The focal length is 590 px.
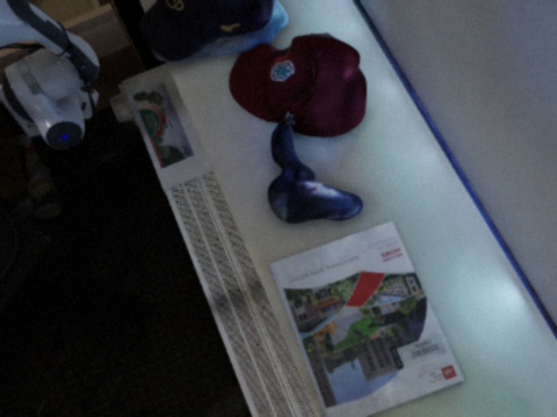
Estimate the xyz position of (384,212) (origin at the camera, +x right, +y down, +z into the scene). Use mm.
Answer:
(184, 7, 1018)

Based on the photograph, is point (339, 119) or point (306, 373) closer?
point (306, 373)

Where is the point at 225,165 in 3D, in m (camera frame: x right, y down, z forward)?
(-0.097, -0.079, 1.068)

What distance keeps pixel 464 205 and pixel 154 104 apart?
70.9cm

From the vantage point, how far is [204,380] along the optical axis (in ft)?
5.566

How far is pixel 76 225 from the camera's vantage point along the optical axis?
1884mm

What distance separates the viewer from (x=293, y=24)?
3.827 feet

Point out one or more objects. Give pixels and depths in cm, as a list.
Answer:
- dark red cap (298, 85): 106.3 cm
- printed booklet (385, 334): 94.2 cm

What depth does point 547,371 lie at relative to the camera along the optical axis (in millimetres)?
912

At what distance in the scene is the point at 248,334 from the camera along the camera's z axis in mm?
1129

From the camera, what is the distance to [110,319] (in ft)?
5.560

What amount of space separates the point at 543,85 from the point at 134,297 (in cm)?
140.6

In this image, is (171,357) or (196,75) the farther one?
(171,357)

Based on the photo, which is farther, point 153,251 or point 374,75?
point 153,251

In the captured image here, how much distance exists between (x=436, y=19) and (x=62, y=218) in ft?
4.689

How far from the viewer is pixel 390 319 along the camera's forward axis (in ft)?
3.118

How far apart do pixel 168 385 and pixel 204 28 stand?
1057mm

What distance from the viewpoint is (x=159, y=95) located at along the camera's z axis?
4.339 feet
